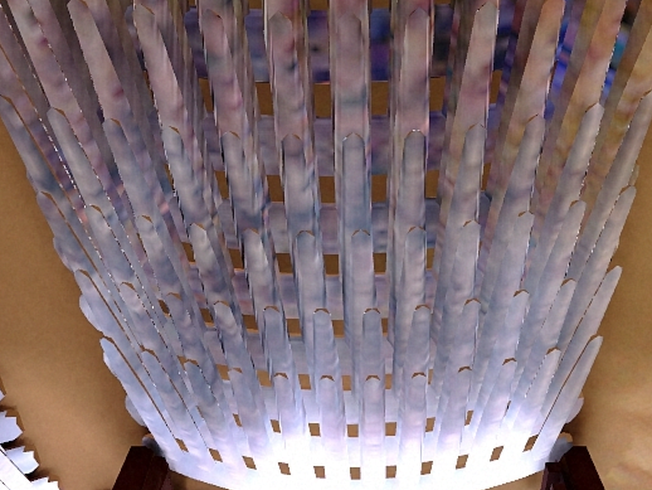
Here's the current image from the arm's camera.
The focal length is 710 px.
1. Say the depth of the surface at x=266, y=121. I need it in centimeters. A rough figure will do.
7 centimeters
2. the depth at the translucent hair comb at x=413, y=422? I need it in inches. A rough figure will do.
3 inches
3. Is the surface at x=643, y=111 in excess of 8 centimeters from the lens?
No
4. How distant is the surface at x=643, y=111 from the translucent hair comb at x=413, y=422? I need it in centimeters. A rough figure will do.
5 centimeters
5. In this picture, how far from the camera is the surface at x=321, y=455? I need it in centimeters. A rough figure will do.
10 centimeters
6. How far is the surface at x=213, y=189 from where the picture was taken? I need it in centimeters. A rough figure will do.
7 centimeters
